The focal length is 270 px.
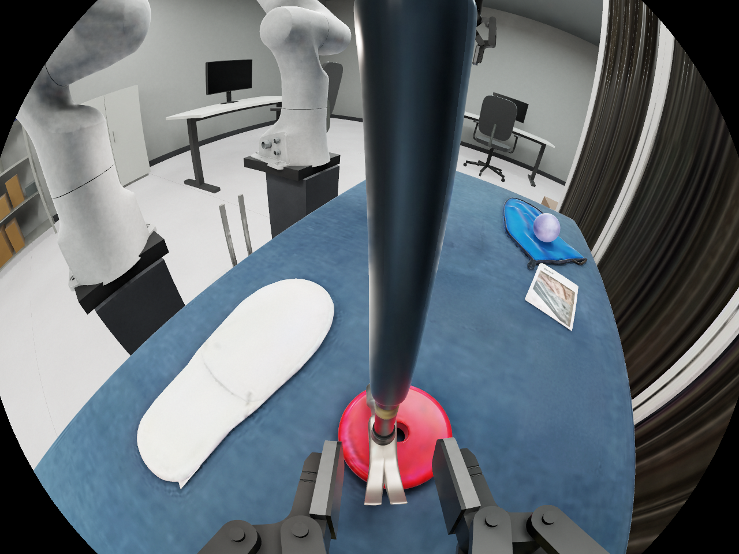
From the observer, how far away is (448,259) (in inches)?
15.73

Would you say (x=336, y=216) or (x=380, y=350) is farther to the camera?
(x=336, y=216)

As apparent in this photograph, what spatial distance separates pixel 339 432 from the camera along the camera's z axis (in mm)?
187

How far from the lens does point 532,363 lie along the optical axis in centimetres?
26.6

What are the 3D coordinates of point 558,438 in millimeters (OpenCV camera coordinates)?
(196, 168, 193)

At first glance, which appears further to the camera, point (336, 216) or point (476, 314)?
point (336, 216)

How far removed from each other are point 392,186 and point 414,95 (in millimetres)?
15

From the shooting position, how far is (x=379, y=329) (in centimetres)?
7.0

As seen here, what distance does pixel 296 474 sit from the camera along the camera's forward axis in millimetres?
165

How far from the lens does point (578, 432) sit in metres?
0.195

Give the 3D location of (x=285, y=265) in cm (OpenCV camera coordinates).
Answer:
(-11.3, -1.5, 34.7)

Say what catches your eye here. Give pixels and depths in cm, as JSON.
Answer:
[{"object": "purple ball", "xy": [549, 227], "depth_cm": 44.9}, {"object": "blue cloth", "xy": [519, 219], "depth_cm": 53.9}, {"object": "white shoe insole", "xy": [239, 387], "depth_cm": 20.2}, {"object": "white picture card", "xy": [558, 295], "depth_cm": 36.3}]

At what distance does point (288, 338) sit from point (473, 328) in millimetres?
210

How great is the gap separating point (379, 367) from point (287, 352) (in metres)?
0.181

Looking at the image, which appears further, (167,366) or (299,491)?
(167,366)

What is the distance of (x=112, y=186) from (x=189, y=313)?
0.214 metres

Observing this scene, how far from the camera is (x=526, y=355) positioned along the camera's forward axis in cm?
27.5

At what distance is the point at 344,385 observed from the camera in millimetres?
232
